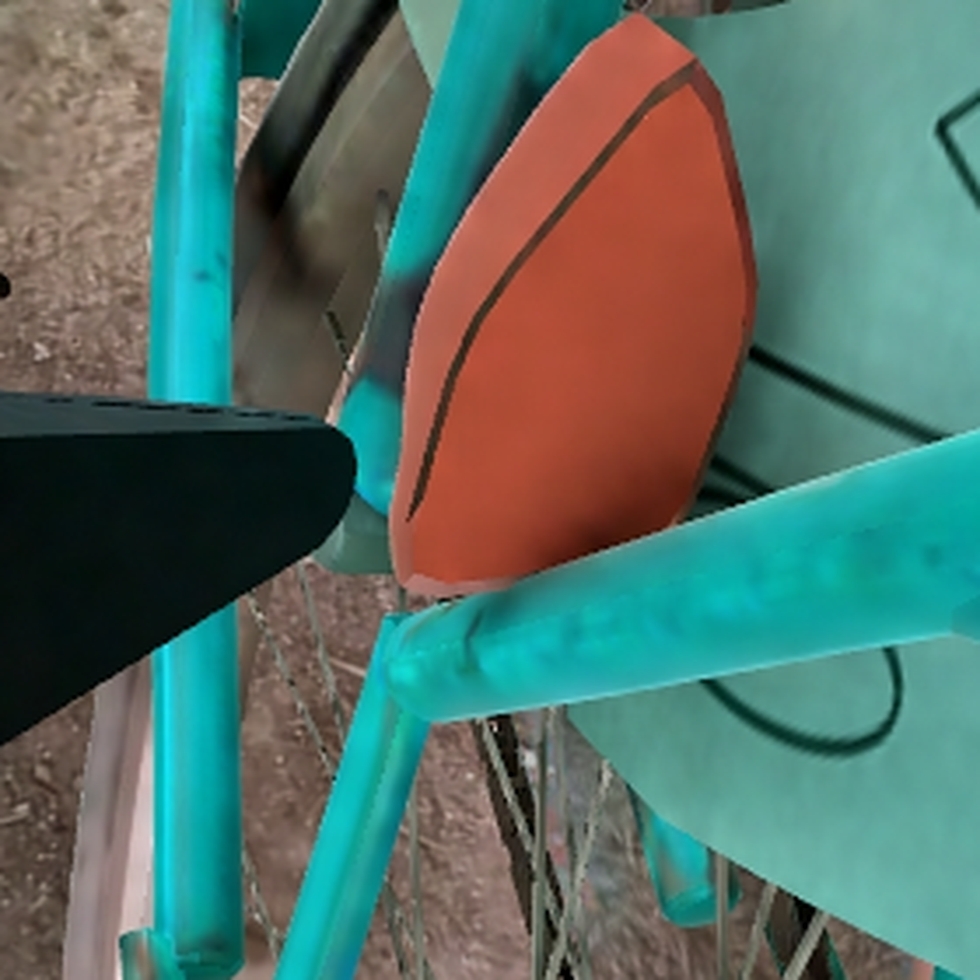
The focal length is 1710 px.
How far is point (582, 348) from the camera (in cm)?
18.8
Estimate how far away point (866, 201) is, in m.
0.193
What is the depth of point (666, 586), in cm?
16.9
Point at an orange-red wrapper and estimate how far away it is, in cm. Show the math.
Location: (614, 250)
Opposite edges: (434, 271), (741, 374)
Span in the image = sqrt((741 - 434)^2 + (374 - 271)^2) = 324 px
True span: about 3.7 cm
Depth = focal length * true span / span in the image = 1710 * 3.7 / 324 = 19.5 cm
